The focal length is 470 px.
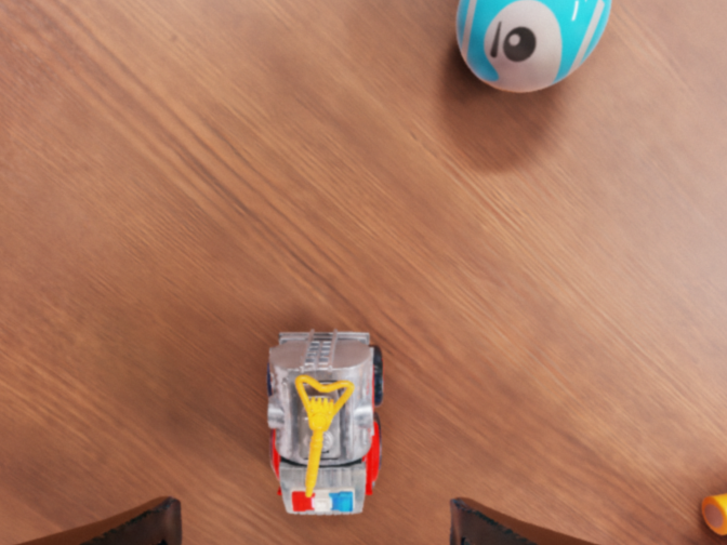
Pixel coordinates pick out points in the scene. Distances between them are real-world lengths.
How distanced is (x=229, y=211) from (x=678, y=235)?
237 millimetres

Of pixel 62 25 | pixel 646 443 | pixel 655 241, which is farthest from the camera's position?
pixel 646 443

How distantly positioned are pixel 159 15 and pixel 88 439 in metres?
0.247

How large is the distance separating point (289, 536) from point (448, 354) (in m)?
0.163

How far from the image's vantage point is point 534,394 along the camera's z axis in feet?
0.932

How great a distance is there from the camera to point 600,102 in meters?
0.244

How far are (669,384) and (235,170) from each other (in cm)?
27.3

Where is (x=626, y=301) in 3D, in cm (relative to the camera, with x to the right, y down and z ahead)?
(14.3, 1.6, 27.1)

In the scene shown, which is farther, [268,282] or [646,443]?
[646,443]

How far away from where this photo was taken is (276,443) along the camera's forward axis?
22.3cm

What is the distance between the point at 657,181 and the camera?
0.836 feet

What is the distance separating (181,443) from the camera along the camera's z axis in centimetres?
28.6

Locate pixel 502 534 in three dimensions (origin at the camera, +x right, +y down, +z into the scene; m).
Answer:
(0.032, 0.062, 0.113)

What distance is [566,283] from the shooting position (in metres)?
0.267

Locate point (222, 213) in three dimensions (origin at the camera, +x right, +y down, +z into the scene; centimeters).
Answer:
(-7.7, -3.2, 25.0)

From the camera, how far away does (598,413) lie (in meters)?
0.289

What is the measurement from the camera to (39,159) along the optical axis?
0.239 m

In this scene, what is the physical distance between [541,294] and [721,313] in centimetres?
9.9

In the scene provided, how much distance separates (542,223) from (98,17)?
245mm

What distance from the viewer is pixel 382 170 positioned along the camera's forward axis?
0.813ft

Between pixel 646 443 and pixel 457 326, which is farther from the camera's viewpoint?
pixel 646 443

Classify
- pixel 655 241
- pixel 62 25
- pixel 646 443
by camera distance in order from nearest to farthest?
pixel 62 25 → pixel 655 241 → pixel 646 443

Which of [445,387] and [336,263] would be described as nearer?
[336,263]
